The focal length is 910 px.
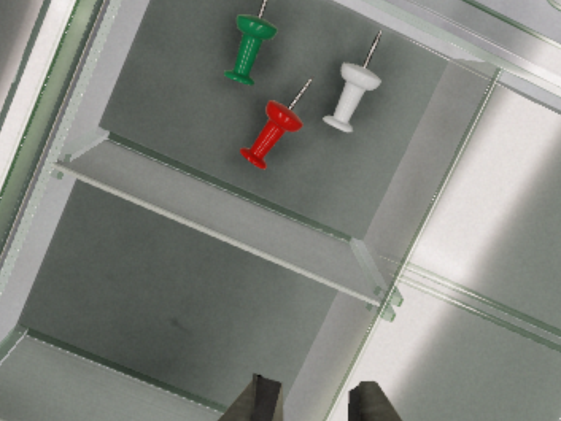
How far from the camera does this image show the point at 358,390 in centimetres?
13.8

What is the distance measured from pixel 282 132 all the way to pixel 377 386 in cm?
7.0

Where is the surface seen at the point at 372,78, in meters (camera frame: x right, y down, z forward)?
(0.019, -0.027, 0.186)

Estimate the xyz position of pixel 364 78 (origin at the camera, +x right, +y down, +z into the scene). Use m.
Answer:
(0.017, -0.027, 0.186)

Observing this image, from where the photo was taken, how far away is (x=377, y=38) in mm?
188

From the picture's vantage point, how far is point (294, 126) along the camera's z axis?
18.8 cm

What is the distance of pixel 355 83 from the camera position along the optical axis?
187 millimetres

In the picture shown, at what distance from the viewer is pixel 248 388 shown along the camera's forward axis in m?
0.136

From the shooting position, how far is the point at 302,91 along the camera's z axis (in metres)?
0.189

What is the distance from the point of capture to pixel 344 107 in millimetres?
190

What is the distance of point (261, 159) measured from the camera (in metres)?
0.192

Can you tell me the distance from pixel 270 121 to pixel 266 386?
0.228ft
